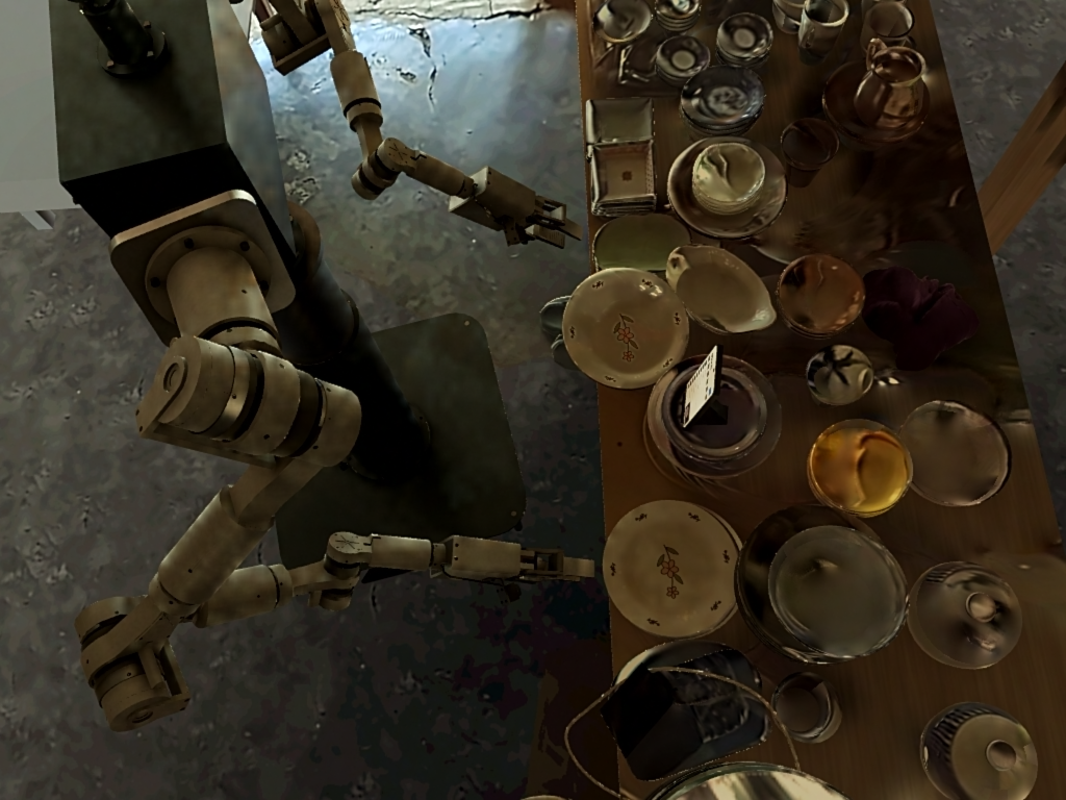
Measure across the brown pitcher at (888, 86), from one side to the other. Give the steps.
Actual size ≈ 9.7 cm
Opposite edges: (862, 79), (922, 97)
Apparent size = √((922 − 862)² + (97 − 79)²) = 63 px
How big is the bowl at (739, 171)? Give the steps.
Actual size ≈ 11.4 cm
Opposite edges: (693, 172), (765, 172)
Apparent size = 765 − 693 = 72 px
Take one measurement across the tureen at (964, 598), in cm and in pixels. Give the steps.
Actual size ≈ 14.0 cm
Opposite edges: (964, 561), (964, 668)
Apparent size = 668 − 561 = 107 px
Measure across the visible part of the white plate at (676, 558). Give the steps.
Actual size ≈ 19.3 cm
Opposite edges: (669, 500), (669, 636)
Apparent size = 636 − 500 = 136 px
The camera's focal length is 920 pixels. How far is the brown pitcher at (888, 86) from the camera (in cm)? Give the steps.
Distance from the camera = focal length × actual size ÷ apparent size = 920 × 9.7 ÷ 63 = 141.7 cm
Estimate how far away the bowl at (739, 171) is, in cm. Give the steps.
Distance from the camera = focal length × actual size ÷ apparent size = 920 × 11.4 ÷ 72 = 145.7 cm
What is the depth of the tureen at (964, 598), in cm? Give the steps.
Distance from the camera = focal length × actual size ÷ apparent size = 920 × 14.0 ÷ 107 = 120.4 cm
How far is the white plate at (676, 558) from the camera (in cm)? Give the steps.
Distance from the camera = focal length × actual size ÷ apparent size = 920 × 19.3 ÷ 136 = 130.6 cm
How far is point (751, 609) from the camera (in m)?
1.22
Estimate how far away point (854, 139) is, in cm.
152.2
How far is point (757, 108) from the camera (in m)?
1.52
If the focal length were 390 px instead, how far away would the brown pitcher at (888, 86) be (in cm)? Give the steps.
Distance from the camera = focal length × actual size ÷ apparent size = 390 × 9.7 ÷ 63 = 60.0 cm
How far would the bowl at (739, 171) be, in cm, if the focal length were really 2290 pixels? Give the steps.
Distance from the camera = focal length × actual size ÷ apparent size = 2290 × 11.4 ÷ 72 = 362.6 cm
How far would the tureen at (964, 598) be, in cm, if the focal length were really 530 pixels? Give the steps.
Distance from the camera = focal length × actual size ÷ apparent size = 530 × 14.0 ÷ 107 = 69.3 cm
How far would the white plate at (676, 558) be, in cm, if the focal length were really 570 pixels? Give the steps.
Distance from the camera = focal length × actual size ÷ apparent size = 570 × 19.3 ÷ 136 = 80.9 cm
